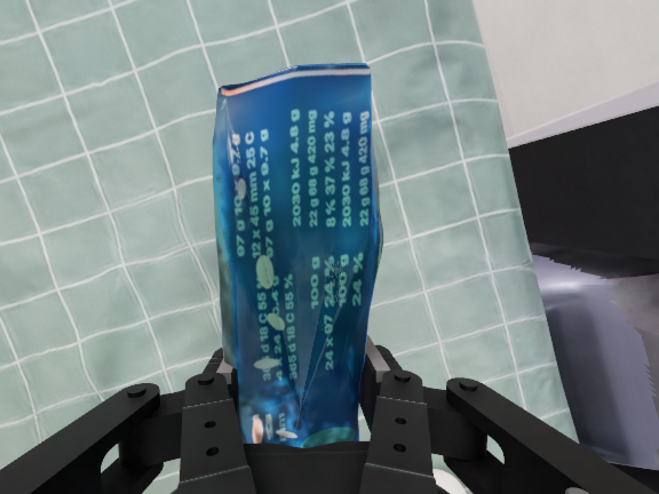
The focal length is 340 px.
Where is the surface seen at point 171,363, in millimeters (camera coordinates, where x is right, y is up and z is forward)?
(-111, -81, 230)

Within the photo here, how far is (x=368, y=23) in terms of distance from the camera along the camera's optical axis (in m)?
0.219

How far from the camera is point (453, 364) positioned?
0.814 ft

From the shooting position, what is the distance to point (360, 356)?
0.395ft

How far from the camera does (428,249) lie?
0.782ft

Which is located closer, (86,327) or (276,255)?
(276,255)

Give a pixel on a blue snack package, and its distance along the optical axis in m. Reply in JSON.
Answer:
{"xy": [308, 189], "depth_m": 0.103}

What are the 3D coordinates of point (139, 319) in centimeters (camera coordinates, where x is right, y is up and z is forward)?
(-13.0, -5.0, 22.4)

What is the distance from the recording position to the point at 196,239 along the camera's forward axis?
22.1 cm

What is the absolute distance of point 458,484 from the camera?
0.825 feet

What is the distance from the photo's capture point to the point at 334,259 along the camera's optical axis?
0.351ft

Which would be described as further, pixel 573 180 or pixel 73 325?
pixel 573 180

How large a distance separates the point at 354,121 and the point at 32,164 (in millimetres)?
226

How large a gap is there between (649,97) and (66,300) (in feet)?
3.047

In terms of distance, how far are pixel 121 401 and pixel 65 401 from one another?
193 millimetres

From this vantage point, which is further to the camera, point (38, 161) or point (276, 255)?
point (38, 161)

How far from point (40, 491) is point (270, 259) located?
73mm

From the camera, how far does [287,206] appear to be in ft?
0.343
